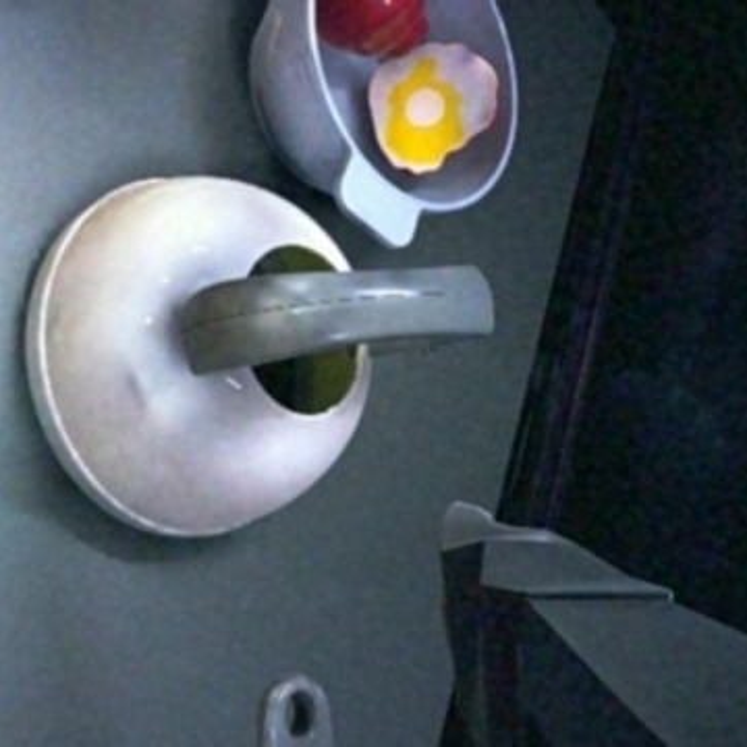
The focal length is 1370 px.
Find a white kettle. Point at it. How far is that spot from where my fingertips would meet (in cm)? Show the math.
Where the fingertips would meet: at (136, 543), depth ≈ 14.8 cm
White kettle: at (220, 343), depth ≈ 39.7 cm
Forward = object depth - fingertip depth = 39.7 - 14.8 = 24.9 cm
Right of the fingertips ≈ 0.7 cm
Down from the fingertips ≈ -2.7 cm
Distance = sqrt(forward^2 + right^2 + down^2) = sqrt(24.9^2 + 0.7^2 + (-2.7)^2) = 25.1 cm
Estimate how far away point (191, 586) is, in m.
0.484
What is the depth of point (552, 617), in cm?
11.1
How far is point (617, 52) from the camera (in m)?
0.710
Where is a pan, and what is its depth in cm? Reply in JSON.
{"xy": [308, 704], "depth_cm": 31.9}
